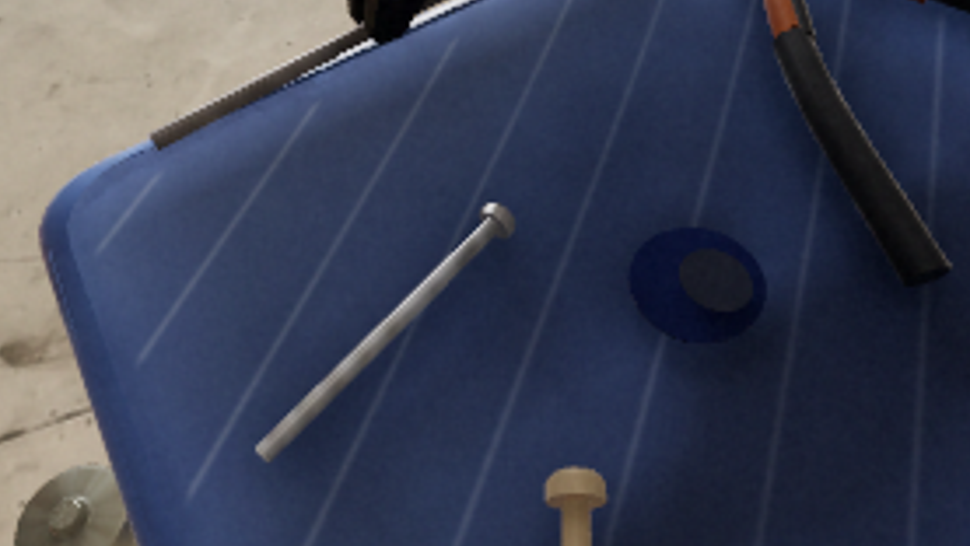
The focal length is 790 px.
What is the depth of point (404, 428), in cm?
14.7
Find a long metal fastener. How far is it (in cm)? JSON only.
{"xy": [358, 33], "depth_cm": 15.5}
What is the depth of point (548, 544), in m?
0.134
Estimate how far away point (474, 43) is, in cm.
20.7
